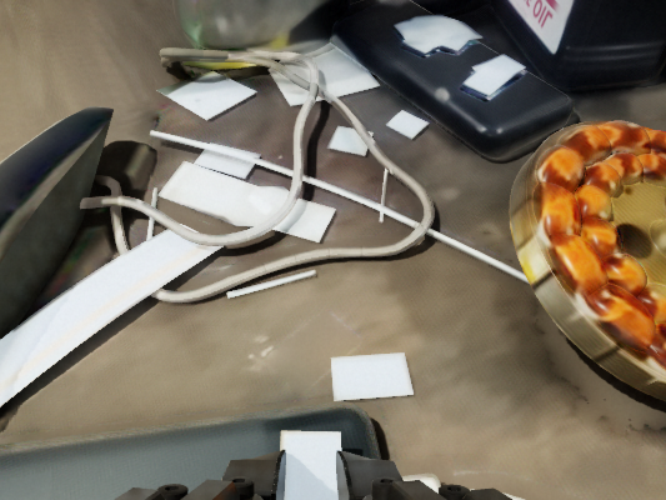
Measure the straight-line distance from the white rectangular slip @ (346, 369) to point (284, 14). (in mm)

220 millimeters

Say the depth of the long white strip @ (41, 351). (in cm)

22.8 centimeters

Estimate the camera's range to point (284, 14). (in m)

0.351 meters

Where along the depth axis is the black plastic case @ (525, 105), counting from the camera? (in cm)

32.9 centimeters

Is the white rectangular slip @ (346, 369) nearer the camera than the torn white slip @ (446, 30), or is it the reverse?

the white rectangular slip

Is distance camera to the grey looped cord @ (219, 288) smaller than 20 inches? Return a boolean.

true

